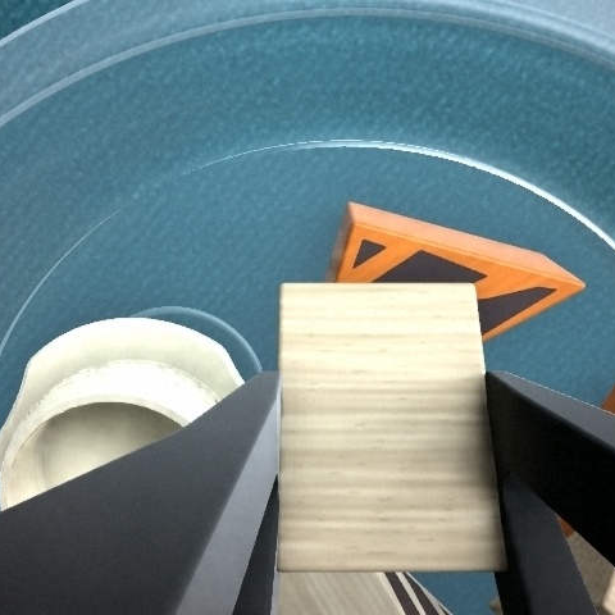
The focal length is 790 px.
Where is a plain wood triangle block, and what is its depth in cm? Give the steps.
Pixel: (397, 358)
Edges: (392, 283), (392, 572)
Size in pixels = 572 − 283 = 289 px
Actual size ≈ 3.9 cm
Distance from the camera = focal length × actual size ÷ size in pixels = 790 × 3.9 ÷ 289 = 10.7 cm
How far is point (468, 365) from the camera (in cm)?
10.5
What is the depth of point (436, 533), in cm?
9.4
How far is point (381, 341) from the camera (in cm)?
10.7
